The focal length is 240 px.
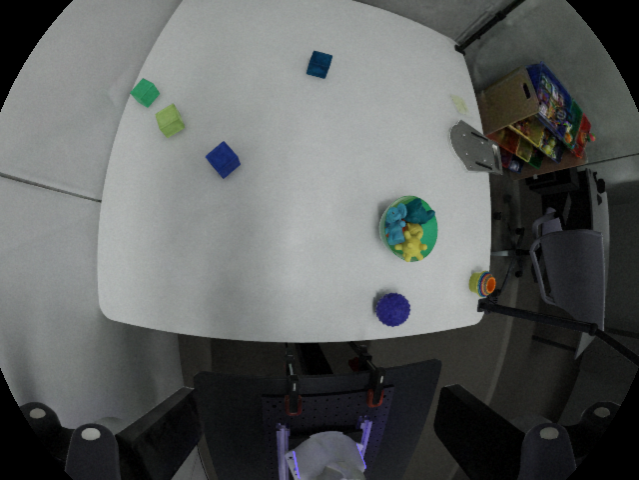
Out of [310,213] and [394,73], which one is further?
[394,73]

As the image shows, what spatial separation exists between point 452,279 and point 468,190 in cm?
29.2

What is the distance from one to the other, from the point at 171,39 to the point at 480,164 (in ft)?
3.673

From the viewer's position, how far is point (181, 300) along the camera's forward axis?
1.595ft

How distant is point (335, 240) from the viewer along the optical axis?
562 millimetres

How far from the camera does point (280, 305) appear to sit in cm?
53.4

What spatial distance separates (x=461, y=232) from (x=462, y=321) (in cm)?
29.0

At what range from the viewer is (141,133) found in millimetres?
462

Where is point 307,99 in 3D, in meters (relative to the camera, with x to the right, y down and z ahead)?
(-0.033, -0.371, 0.552)

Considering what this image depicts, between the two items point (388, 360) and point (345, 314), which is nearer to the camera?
point (345, 314)

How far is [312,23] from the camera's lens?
557mm

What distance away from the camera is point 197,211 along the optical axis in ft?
1.633

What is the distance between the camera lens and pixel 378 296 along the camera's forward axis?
583mm

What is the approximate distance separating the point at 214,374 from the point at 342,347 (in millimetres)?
920

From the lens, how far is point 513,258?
1.320 meters

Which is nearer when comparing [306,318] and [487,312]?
[306,318]

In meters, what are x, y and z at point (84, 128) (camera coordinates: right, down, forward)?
(-0.549, -0.260, 0.311)
